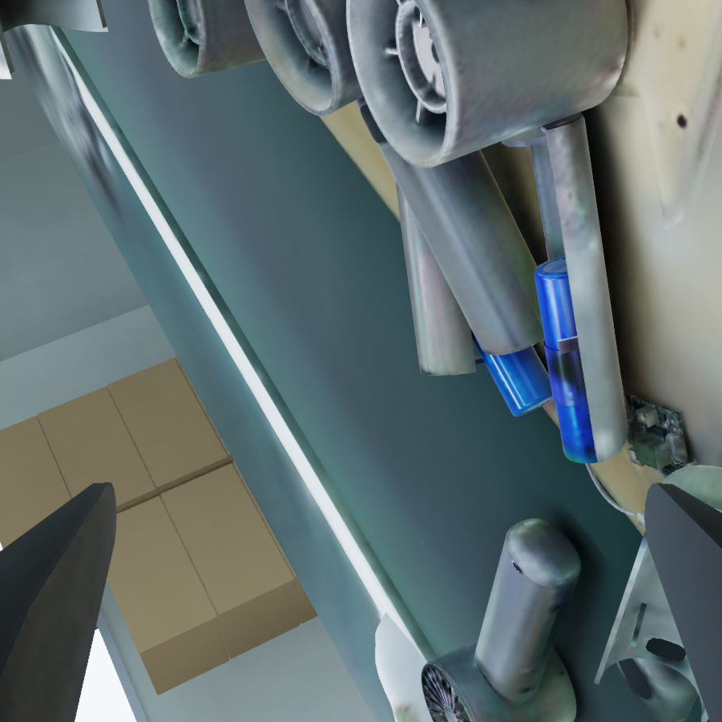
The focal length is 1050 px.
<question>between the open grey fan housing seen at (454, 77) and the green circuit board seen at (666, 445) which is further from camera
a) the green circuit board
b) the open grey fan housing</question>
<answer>a)</answer>
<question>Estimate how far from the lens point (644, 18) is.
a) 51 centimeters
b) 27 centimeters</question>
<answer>b)</answer>
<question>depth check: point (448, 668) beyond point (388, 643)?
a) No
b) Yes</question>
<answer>a)</answer>
